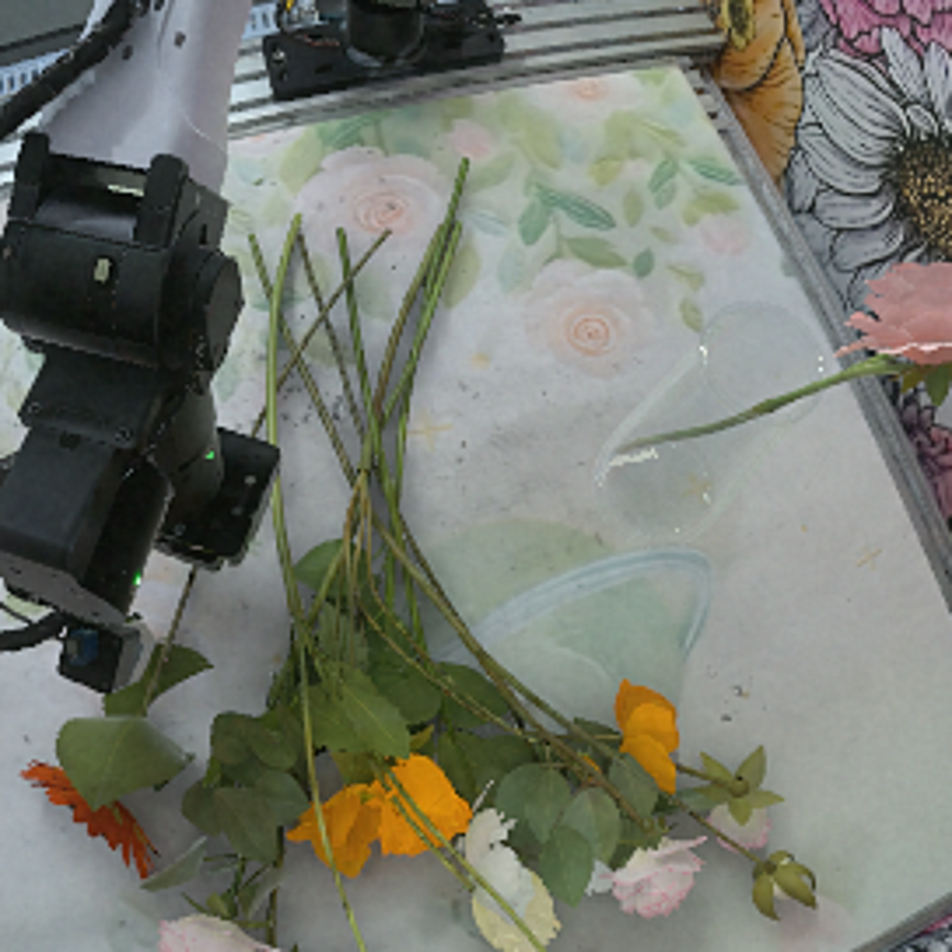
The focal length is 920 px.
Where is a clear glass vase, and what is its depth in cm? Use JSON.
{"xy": [656, 456], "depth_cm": 49.6}
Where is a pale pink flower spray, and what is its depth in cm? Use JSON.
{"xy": [222, 946], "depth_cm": 39.0}
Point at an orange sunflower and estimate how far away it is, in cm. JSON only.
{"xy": [110, 750], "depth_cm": 42.8}
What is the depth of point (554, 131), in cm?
72.4
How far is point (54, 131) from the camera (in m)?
0.27
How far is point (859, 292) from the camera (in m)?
0.73
